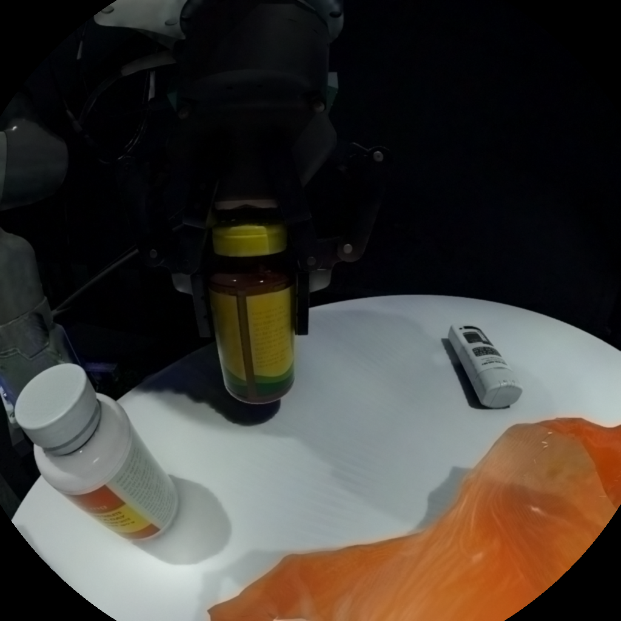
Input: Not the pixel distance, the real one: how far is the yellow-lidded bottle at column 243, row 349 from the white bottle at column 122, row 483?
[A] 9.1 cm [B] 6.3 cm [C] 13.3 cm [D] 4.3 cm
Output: [A] 9.1 cm
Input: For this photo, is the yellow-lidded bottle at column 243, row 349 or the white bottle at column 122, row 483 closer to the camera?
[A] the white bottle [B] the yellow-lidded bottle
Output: [A] the white bottle
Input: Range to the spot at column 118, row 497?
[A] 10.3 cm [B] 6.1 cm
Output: [B] 6.1 cm
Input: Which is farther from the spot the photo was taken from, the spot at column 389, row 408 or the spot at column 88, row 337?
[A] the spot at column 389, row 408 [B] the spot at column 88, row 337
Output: [B] the spot at column 88, row 337
